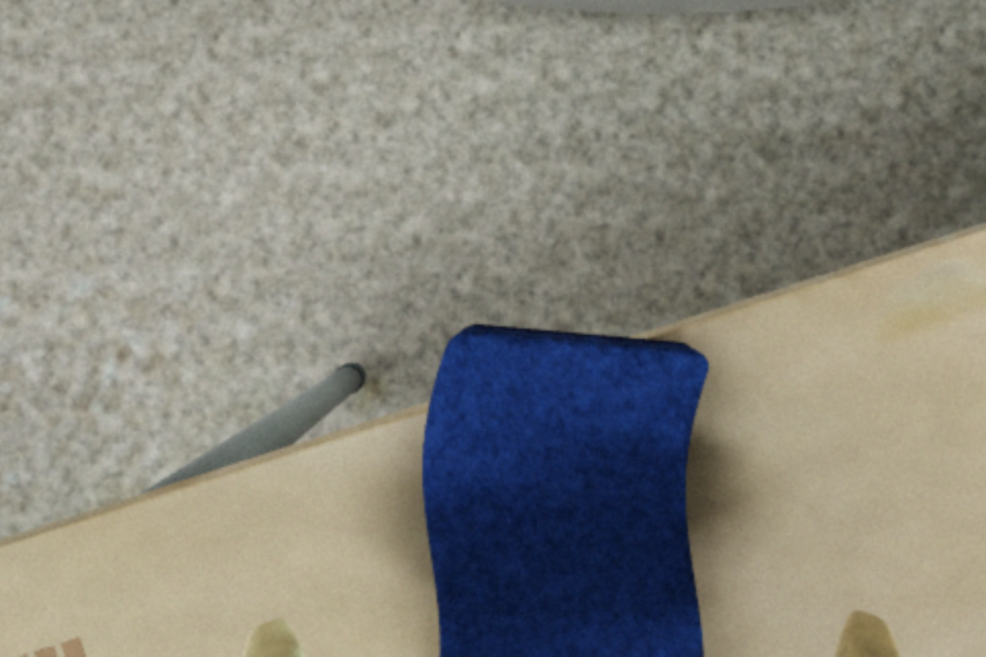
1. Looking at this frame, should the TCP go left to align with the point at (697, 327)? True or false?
False.
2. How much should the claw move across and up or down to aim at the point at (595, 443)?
Right: 1 cm, up: 2 cm.
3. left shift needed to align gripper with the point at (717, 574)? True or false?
False.
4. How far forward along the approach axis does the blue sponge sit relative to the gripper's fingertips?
2 cm.
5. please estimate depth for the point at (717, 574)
19 cm.
